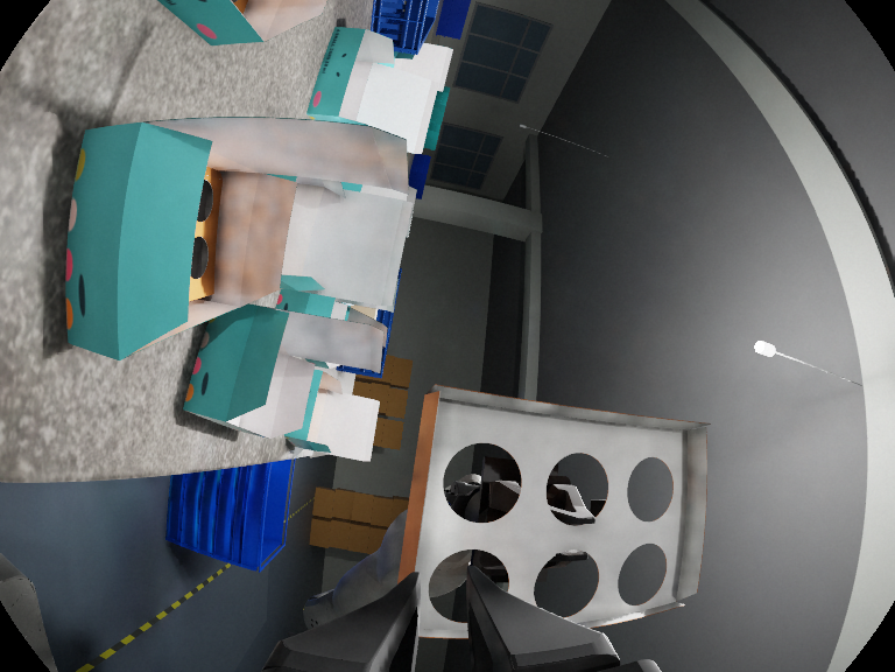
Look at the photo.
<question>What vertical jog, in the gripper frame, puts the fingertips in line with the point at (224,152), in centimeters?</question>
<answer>24.0 cm up.</answer>
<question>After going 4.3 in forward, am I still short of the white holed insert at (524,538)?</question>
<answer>No.</answer>
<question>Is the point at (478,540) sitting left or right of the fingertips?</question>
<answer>Right.</answer>
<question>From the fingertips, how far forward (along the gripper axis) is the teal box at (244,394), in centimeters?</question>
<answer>24.4 cm.</answer>
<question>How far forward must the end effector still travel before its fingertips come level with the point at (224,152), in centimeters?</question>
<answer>10.1 cm.</answer>
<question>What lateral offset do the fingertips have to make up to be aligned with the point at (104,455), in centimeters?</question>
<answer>29.1 cm left.</answer>
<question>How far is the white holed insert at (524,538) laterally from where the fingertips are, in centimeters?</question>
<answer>4.3 cm right.</answer>
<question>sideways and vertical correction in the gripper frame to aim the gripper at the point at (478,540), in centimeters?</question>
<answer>1.7 cm right, 1.3 cm down.</answer>
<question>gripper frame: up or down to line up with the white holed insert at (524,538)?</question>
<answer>Down.</answer>
